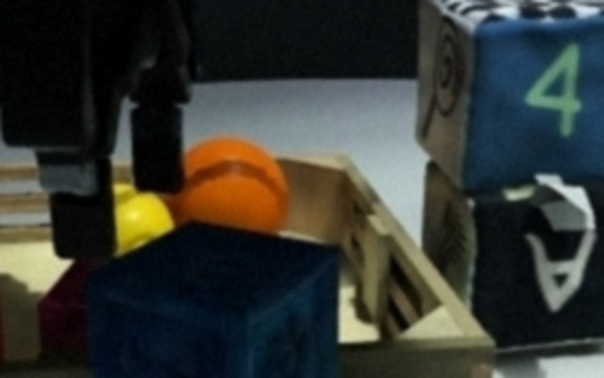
> I want to know how far the spot at pixel (418, 339) is from the camera. [inches] Number only.
14.0
> Along the viewing direction, how far away is the patterned cube seen at (534, 91)? [inches] Number only.
16.7
> closer to camera: the spot at pixel (354, 293) or the blue cube seen at (231, 339)?
blue cube seen at (231, 339)
